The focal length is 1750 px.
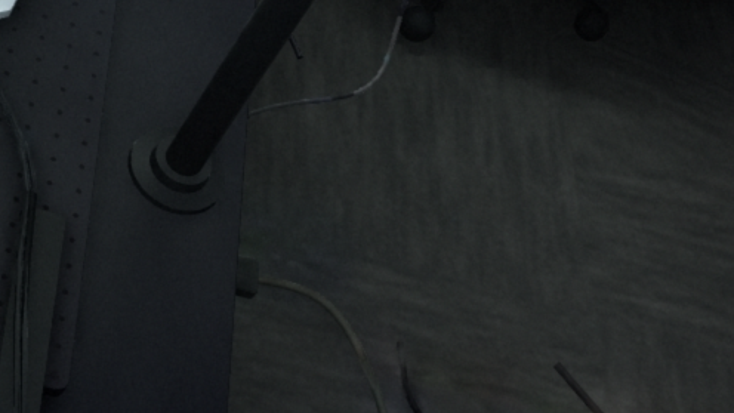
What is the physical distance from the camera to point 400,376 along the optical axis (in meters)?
2.459

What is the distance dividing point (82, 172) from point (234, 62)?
17.8cm

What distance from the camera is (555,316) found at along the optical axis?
104.41 inches

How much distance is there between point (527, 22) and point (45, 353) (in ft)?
5.821

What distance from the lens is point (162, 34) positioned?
1622 mm

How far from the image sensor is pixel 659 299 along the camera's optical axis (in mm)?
2769

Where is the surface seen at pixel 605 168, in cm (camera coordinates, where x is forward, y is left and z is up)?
(288.0, -39.3, 6.4)

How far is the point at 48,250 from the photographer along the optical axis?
1402mm

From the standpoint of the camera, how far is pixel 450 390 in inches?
97.89

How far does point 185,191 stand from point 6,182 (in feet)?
0.529

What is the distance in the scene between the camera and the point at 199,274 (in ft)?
4.898

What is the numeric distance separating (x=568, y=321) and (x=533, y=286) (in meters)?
0.075

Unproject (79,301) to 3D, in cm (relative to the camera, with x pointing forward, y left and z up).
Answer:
(141.0, 23.2, -7.6)

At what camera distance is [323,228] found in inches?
100.12

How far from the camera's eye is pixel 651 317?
274.0 centimetres

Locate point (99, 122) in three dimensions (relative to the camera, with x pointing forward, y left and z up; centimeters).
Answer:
(151.8, 23.3, 7.3)
